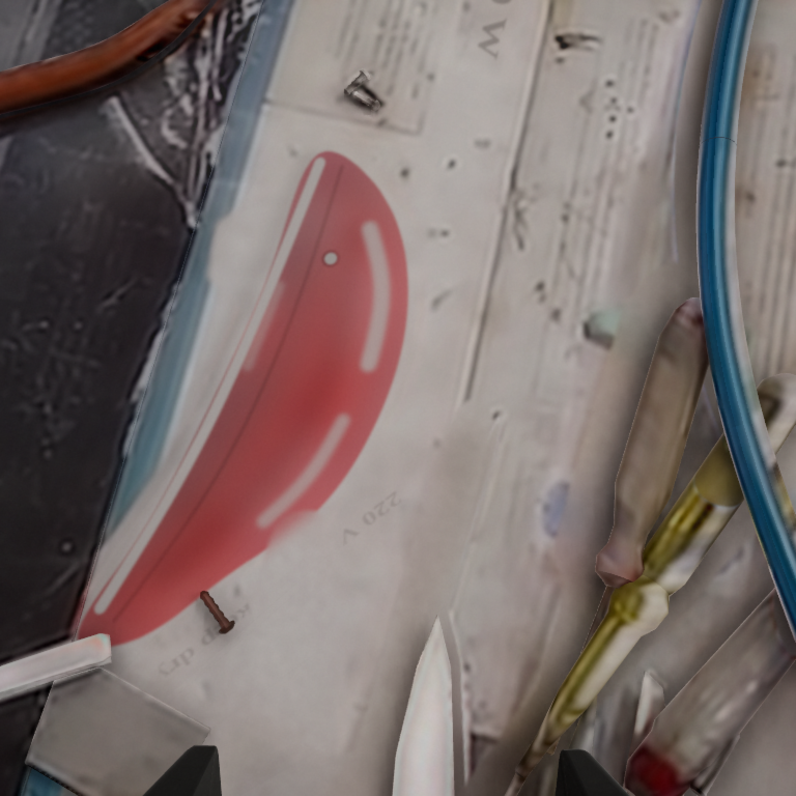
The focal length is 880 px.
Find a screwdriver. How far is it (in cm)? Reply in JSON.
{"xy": [636, 484], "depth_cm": 23.4}
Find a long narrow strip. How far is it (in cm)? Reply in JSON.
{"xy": [16, 681], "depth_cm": 22.6}
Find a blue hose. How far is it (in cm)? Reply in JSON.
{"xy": [761, 485], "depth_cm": 22.5}
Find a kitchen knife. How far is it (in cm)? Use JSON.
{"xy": [433, 709], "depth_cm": 23.0}
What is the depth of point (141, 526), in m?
0.243
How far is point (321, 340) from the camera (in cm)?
25.5
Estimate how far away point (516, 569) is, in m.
0.243
